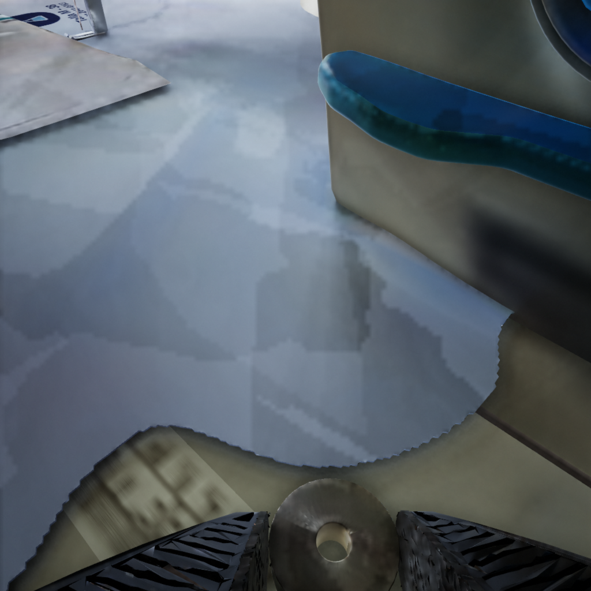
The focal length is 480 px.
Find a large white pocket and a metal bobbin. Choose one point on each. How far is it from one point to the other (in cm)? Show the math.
Large white pocket: at (63, 85), depth ≈ 27.2 cm
Metal bobbin: at (361, 525), depth ≈ 8.2 cm
Gap across the image ≈ 21.5 cm
Depth gap = 27.2 - 8.2 = 19.0 cm
Straight-line distance = √(gap across the image² + depth gap²) = √(21.5² + 19.0²) = 28.7 cm
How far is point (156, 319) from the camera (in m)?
0.149
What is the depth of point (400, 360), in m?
0.137
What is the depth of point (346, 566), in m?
0.078
